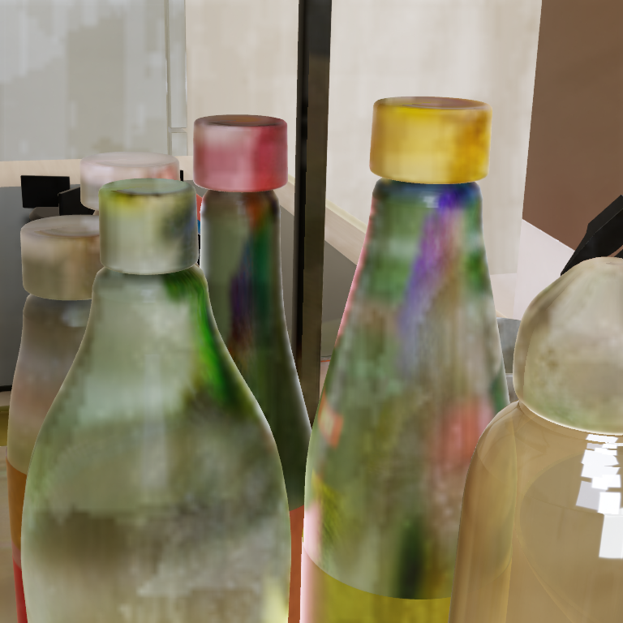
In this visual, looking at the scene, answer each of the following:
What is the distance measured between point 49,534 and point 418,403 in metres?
0.104

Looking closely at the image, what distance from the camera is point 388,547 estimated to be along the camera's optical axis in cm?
28.4

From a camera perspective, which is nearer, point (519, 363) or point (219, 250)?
point (519, 363)

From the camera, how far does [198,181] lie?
31.4 cm

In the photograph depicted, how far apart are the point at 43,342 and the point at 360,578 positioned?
132 millimetres

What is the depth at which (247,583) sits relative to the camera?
0.845ft

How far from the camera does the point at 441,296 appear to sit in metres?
0.273

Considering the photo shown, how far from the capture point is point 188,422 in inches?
9.76

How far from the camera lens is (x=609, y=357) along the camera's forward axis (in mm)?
216

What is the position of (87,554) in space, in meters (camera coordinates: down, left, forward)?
(0.060, 0.056, 0.246)

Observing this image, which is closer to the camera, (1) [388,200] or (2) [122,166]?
(1) [388,200]

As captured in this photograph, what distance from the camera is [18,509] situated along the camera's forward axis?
352 mm

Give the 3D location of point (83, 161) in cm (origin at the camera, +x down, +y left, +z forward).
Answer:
(-6.2, 9.4, 41.0)

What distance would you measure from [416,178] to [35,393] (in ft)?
0.507

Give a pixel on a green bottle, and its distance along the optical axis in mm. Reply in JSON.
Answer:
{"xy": [154, 502], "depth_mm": 243}

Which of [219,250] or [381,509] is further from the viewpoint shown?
[219,250]

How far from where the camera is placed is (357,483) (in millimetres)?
284

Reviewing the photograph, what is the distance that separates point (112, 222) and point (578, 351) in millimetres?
114
